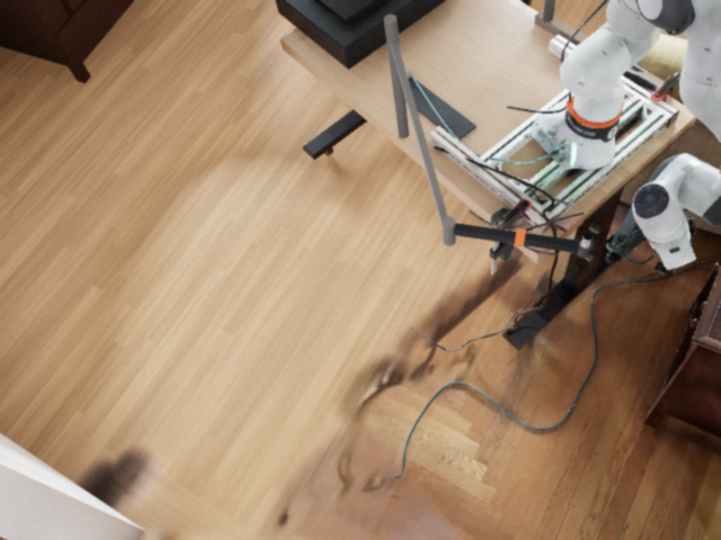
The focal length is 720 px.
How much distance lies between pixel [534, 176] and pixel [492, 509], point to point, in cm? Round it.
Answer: 102 centimetres
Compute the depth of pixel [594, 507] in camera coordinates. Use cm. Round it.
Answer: 215 centimetres
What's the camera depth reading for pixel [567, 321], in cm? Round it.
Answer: 245 centimetres
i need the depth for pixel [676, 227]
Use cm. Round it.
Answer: 147 centimetres
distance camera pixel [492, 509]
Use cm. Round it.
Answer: 218 centimetres
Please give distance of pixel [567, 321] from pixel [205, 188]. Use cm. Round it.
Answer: 151 centimetres
